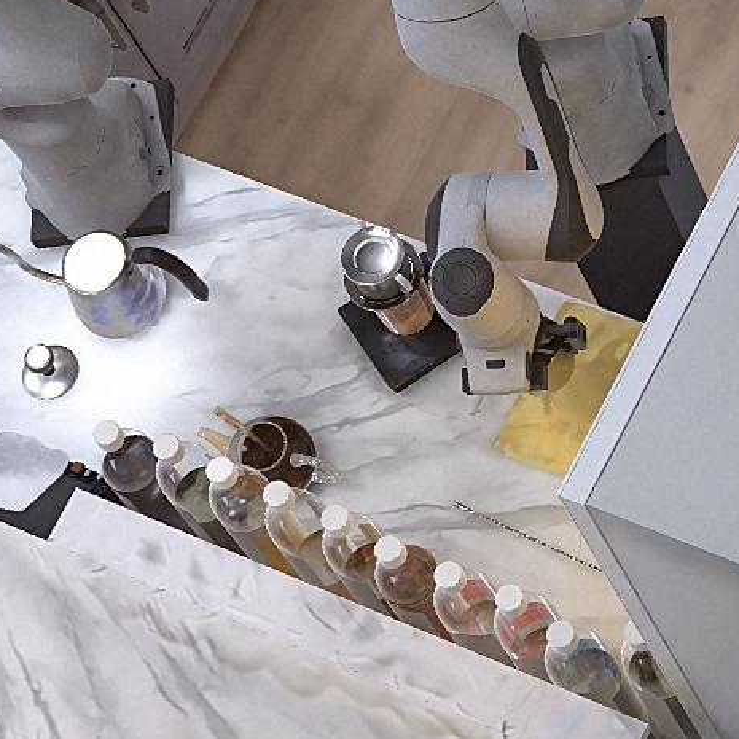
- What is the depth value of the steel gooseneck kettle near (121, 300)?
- roughly 4.67 meters
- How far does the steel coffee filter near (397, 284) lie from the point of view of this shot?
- roughly 4.49 meters
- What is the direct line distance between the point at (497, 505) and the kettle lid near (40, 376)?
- roughly 0.61 meters
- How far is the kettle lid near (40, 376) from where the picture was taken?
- roughly 4.73 meters
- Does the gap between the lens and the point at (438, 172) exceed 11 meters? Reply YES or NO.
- NO
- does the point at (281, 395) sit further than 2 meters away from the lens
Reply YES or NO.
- YES
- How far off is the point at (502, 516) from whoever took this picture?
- roughly 4.49 meters
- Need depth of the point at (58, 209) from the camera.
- roughly 4.74 meters
